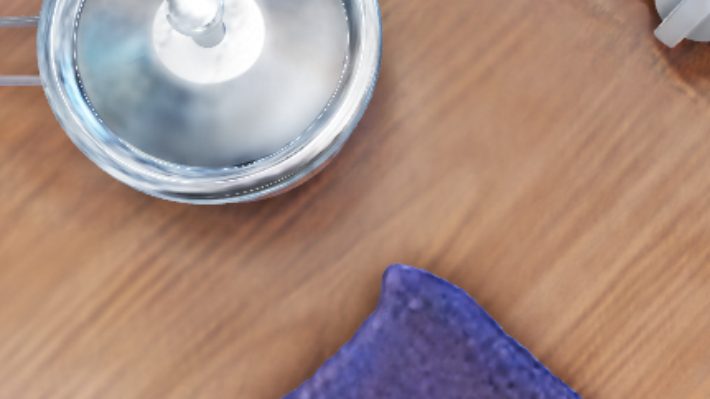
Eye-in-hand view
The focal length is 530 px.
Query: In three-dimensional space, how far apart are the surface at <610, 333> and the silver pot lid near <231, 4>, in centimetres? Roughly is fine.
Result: ~16 centimetres.
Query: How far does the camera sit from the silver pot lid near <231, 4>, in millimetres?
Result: ~162 millimetres.
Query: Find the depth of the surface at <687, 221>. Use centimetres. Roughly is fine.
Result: ~17 centimetres.
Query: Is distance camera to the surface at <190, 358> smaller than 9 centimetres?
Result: No.
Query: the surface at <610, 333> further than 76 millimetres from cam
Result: Yes.
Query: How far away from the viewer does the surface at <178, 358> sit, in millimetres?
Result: ~172 millimetres.
